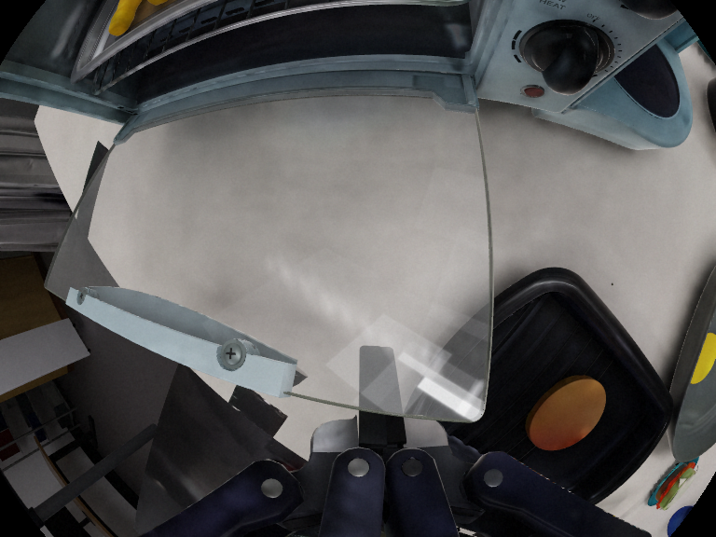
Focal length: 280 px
Operator: Which one is less deep in the scene, the spot at pixel (231, 25) or the toy burger patty at pixel (579, 394)? Tell me briefly.
Robot: It's the spot at pixel (231, 25).
Operator: From this vantage point, how far off is the spot at pixel (184, 410)? Tell me briefly.
Robot: It's 29 cm away.
Operator: Could you estimate how far the spot at pixel (660, 319) is from the camera? Tell me briefly.
Robot: I'd say 13 cm.
Operator: Is the spot at pixel (422, 72) less than 20 cm from the camera?
Robot: yes
Operator: how far between the spot at pixel (184, 410) and the toy burger patty at pixel (579, 394)
Tell me briefly.
Robot: They're about 42 cm apart.
Operator: I'm wondering how far the spot at pixel (660, 319) is from the spot at pixel (499, 48). Tell me briefly.
Robot: Straight line: 24 cm.
Operator: Looking at this photo, what's the depth of the spot at pixel (499, 48)? Tell me briefly.
Robot: About 8 cm.
